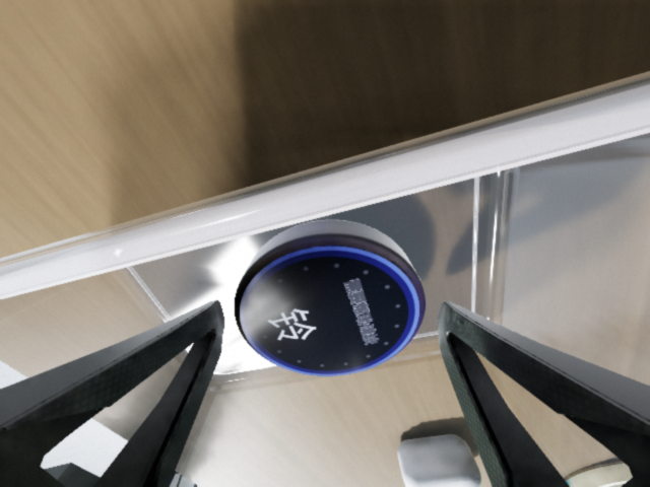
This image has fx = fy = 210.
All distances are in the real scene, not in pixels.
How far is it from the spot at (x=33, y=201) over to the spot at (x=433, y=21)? 172 mm
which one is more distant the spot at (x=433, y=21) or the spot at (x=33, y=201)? The spot at (x=33, y=201)
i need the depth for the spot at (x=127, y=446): 63 mm
